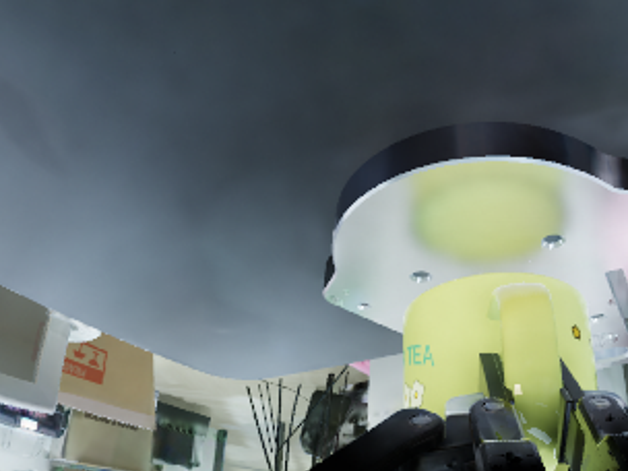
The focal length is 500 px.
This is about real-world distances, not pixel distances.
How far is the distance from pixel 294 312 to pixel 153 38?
0.735 feet

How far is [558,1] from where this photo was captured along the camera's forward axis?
0.422ft

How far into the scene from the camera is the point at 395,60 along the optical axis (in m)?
0.161

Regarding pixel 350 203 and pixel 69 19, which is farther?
pixel 350 203

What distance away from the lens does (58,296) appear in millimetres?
365

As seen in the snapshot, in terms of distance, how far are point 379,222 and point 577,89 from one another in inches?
3.80

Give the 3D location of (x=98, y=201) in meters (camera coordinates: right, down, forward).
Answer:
(-0.116, -0.020, 0.251)

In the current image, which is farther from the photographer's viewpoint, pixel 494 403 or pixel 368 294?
pixel 368 294

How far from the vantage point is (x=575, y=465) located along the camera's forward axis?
0.345 feet

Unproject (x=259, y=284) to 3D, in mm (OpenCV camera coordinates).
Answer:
(-35, 30, 312)

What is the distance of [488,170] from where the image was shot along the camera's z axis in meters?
0.171

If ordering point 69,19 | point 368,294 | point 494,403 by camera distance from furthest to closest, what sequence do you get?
point 368,294
point 69,19
point 494,403

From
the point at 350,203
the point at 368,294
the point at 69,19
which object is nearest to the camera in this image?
the point at 69,19

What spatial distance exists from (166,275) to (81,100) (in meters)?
0.150

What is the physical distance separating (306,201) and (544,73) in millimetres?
122

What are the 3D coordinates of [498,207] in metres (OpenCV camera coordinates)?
(0.073, -0.012, 0.189)

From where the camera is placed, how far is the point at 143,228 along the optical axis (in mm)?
269

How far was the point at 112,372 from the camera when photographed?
1.244 m

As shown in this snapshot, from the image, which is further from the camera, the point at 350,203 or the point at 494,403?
the point at 350,203

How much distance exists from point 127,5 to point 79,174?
0.107m

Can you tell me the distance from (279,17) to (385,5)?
34mm

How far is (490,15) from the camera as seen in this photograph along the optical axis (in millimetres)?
139

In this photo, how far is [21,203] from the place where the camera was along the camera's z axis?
25.8 centimetres
